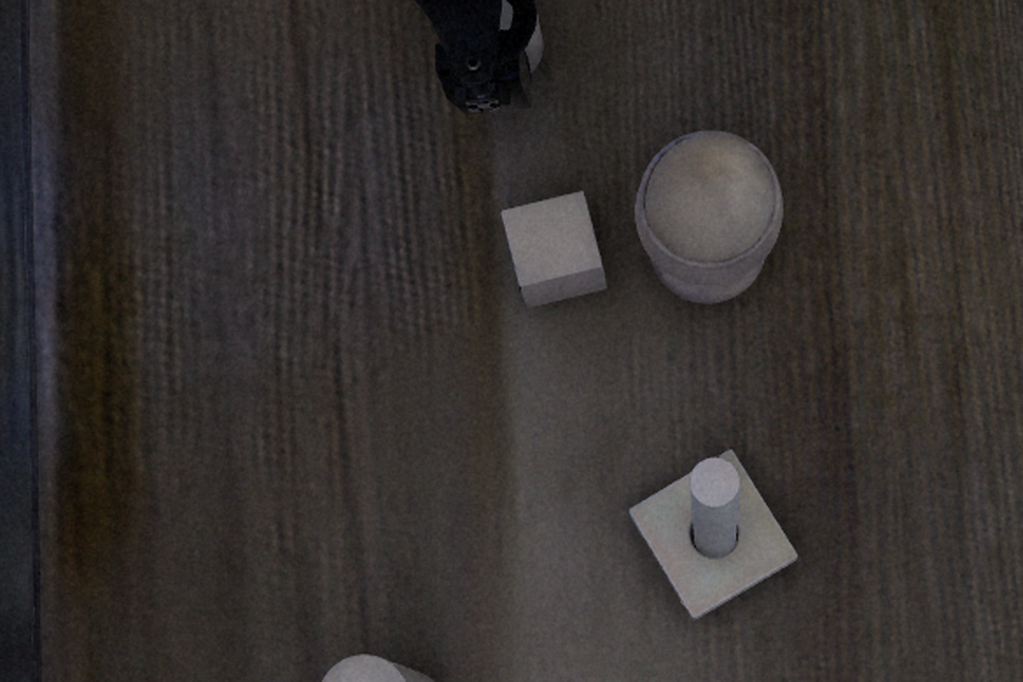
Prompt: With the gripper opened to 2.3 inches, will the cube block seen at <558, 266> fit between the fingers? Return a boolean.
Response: True

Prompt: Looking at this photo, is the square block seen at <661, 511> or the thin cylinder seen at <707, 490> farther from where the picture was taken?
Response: square block

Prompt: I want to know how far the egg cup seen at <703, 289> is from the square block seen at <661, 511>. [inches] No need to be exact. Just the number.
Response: 3

